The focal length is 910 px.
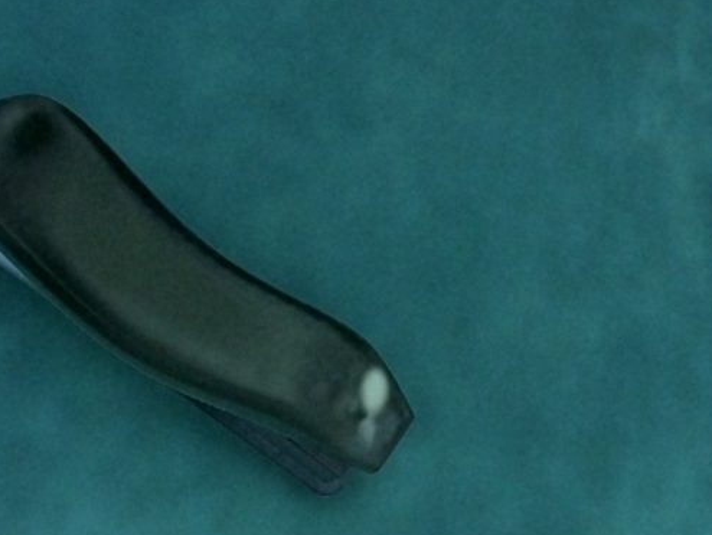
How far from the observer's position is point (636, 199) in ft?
0.935

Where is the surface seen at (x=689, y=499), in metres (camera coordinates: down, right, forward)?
(0.068, 0.098, 0.259)

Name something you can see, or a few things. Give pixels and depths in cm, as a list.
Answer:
- black stapler [51, 222]: 18.6 cm

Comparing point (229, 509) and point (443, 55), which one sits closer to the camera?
point (229, 509)

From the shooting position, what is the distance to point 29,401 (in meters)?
0.223

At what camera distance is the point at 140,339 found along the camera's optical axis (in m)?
0.189

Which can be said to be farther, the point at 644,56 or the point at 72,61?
the point at 644,56

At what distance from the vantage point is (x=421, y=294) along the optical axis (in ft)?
0.842

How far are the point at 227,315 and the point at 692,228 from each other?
0.166 metres

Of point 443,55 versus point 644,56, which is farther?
point 644,56

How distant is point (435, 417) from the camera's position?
24.7 cm

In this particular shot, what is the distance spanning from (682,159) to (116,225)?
189 mm

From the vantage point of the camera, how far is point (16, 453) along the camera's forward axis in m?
0.219

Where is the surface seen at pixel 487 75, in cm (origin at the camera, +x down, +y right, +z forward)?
(-5.9, 4.1, 28.4)

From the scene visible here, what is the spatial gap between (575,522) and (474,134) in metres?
0.118

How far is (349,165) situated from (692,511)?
142 millimetres

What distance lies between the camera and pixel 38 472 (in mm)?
219

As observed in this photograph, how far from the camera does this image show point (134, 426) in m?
0.227
